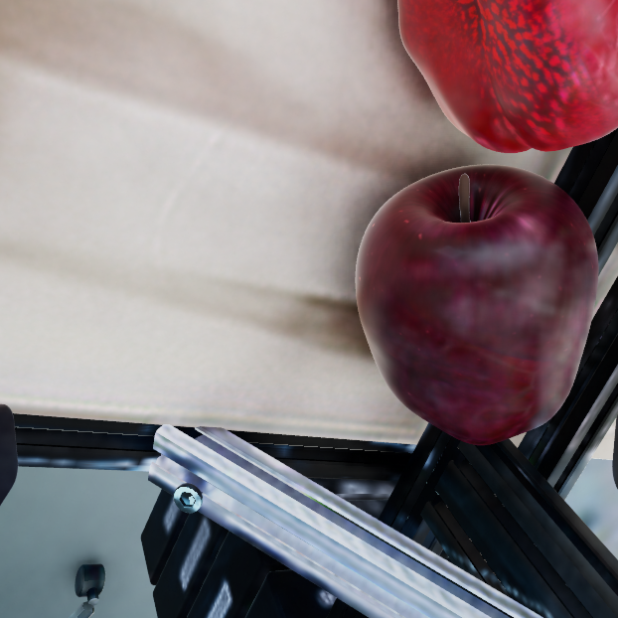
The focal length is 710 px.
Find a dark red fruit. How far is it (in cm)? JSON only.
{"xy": [480, 267], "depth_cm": 17.6}
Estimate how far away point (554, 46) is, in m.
0.15
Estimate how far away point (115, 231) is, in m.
0.19
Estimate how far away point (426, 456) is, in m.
0.28
